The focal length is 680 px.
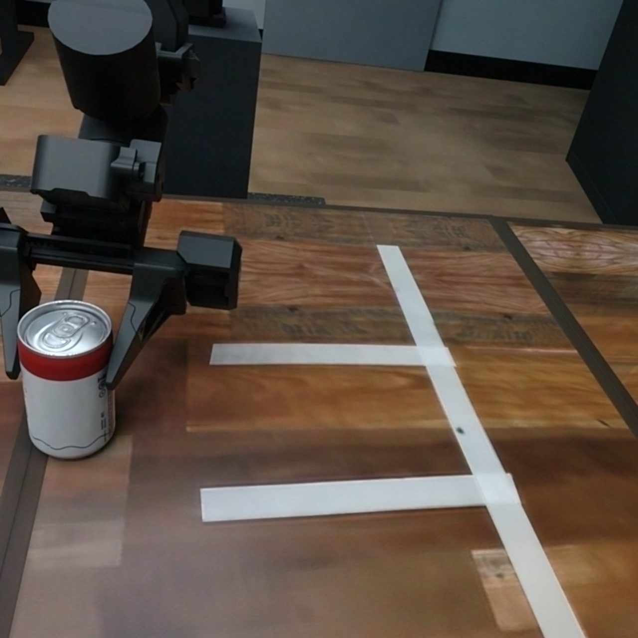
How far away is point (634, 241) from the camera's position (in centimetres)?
80.7

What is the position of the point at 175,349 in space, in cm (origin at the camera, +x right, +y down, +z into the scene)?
(-11.2, 2.3, 52.7)

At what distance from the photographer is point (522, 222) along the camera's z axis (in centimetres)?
80.2

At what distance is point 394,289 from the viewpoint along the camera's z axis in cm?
64.2

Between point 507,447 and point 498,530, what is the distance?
77 millimetres

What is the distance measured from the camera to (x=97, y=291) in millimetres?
571

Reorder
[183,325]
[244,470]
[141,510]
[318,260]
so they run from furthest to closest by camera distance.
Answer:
[318,260] > [183,325] > [244,470] > [141,510]

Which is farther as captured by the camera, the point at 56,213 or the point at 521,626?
the point at 56,213

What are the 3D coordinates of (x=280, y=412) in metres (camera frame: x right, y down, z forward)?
(-0.028, 0.068, 0.489)

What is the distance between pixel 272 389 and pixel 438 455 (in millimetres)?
131

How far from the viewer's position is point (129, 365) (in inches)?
16.44

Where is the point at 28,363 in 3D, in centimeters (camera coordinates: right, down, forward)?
(-16.4, 2.5, 38.1)

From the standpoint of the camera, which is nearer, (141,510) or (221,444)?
(141,510)

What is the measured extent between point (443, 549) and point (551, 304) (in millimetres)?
328

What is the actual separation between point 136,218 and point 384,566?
25.7 centimetres

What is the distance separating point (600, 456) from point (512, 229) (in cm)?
35.0

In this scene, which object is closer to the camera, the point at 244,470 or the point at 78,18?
the point at 78,18

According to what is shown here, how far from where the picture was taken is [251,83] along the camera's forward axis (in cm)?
76.2

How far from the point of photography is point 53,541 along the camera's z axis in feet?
1.250

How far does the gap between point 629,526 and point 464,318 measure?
0.231 m

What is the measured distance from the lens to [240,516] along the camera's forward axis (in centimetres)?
41.2

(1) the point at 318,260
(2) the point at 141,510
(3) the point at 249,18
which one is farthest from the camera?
(3) the point at 249,18

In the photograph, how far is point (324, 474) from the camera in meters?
0.449
